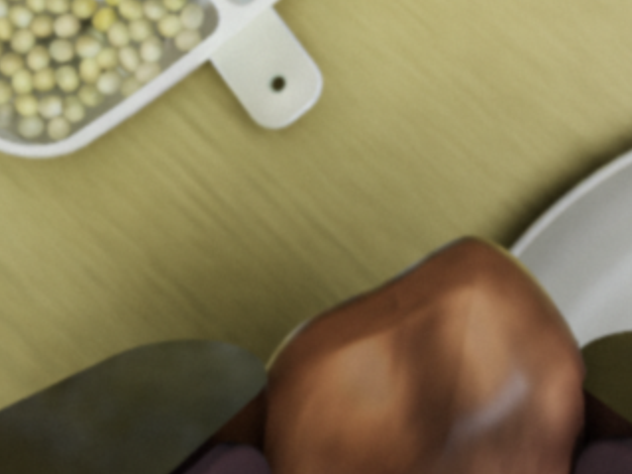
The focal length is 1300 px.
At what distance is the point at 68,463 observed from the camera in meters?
0.131

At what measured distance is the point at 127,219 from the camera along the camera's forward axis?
1.275 ft

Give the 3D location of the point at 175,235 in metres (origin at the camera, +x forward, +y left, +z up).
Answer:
(0.386, 0.041, 0.001)

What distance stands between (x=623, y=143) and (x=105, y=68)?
5.78 inches

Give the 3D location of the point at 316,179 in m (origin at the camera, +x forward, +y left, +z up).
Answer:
(0.377, 0.000, 0.017)

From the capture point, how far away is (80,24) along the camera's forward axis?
0.376 metres

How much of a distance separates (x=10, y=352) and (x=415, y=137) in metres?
0.138

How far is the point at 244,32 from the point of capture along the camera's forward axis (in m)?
0.358

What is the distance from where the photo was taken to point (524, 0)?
0.366 metres

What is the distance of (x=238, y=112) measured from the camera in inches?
15.05

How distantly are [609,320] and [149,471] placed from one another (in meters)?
0.248

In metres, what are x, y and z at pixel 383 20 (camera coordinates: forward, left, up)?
(0.374, -0.019, 0.062)

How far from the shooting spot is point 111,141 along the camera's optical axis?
390 mm

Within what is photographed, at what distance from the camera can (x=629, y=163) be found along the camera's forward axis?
12.83 inches

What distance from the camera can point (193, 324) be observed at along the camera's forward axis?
0.384 metres
